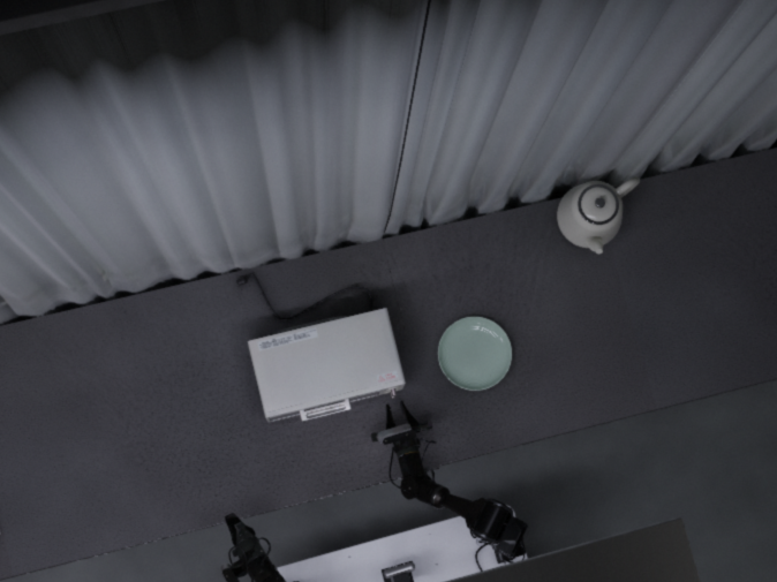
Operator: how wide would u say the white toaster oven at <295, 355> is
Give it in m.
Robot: It's about 0.23 metres across.
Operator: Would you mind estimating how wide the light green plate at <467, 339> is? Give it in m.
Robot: Around 0.19 metres across.
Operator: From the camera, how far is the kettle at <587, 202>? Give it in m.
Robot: Depth: 4.34 metres.
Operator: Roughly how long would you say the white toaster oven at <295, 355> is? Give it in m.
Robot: That's around 0.36 metres.
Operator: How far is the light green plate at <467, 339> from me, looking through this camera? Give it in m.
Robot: About 4.46 metres.
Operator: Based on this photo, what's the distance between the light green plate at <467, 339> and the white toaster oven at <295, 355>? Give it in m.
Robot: I'd say 0.49 metres.
